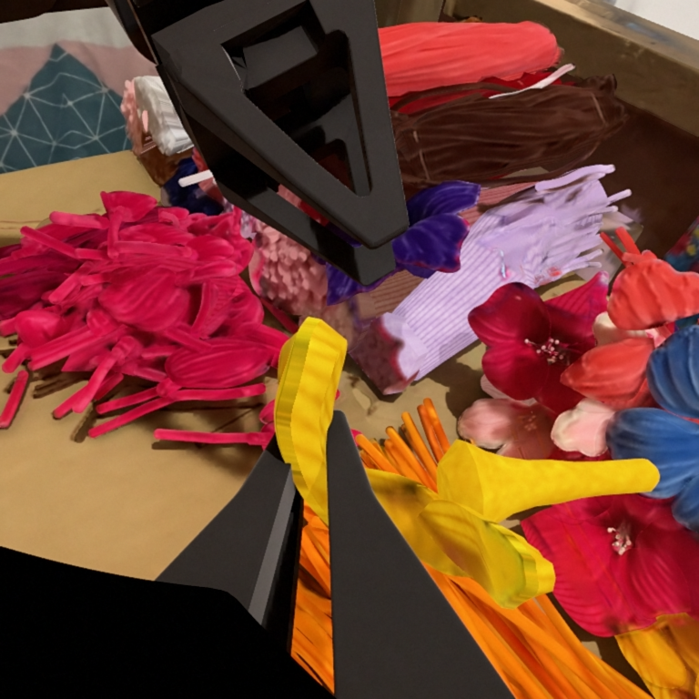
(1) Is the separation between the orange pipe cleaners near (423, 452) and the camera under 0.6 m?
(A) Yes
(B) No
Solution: (A) Yes
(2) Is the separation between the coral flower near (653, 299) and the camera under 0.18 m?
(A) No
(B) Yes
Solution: (A) No
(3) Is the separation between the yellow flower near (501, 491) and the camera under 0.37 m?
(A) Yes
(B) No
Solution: (A) Yes
